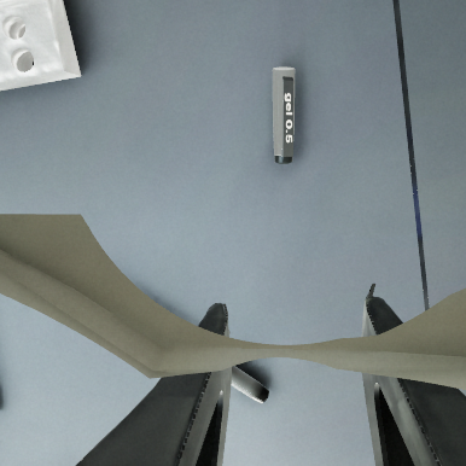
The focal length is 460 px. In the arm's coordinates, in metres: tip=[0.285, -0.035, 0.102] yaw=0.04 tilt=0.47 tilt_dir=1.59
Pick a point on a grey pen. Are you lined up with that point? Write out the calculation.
Grey pen: pixel (240, 377)
Spot straight below the gripper: (289, 221)
Error right in the image ≈ -0.027 m
Error up in the image ≈ -0.087 m
Image right, in the arm's axes = (cos(yaw), sin(yaw)) = (cos(0.04), sin(0.04)) = (0.999, 0.040)
Image up, in the arm's axes = (-sin(yaw), cos(yaw)) = (-0.040, 0.999)
Move = error right × image right + error up × image up = -0.027 × (0.999, 0.040) + (-0.087) × (-0.040, 0.999) = (-0.023, -0.088) m
New position = tip + move = (0.285, -0.035) + (-0.023, -0.088) = (0.262, -0.123) m
Distance to move = √((-0.023)² + (-0.088)²) = 0.091 m
Lined up (within 0.02 m)? 0.091 ≥ 0.02, so no
